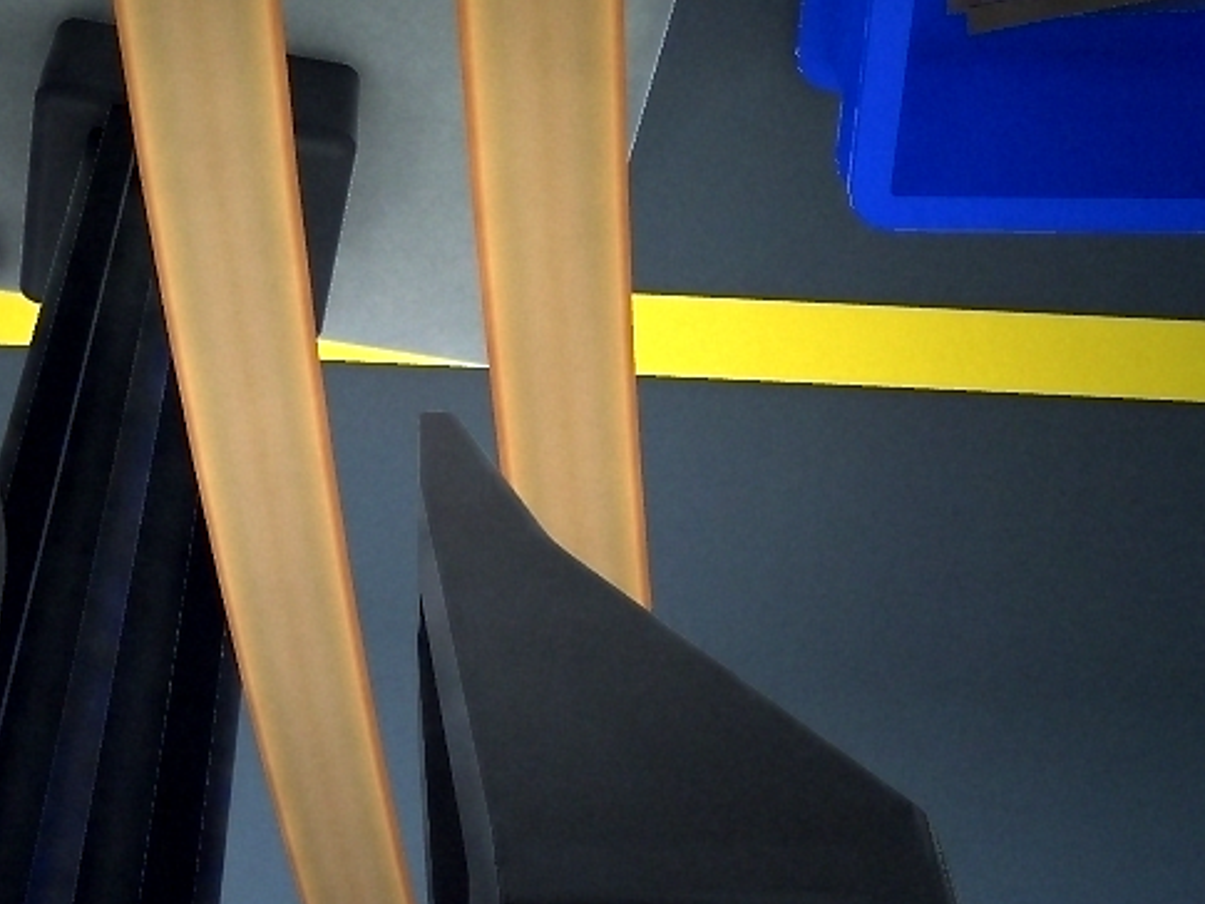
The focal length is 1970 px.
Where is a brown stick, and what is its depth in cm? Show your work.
Location: (252, 430)
Edges: (184, 416), (325, 396)
Size in the image = √((325 − 184)² + (416 − 396)²) = 142 px
Real size ≈ 1.8 cm
Distance from the camera = focal length × real size ÷ size in the image = 1970 × 1.8 ÷ 142 = 25.0 cm
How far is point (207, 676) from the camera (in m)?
0.656
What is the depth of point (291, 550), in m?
0.263
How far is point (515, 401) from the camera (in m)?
0.246
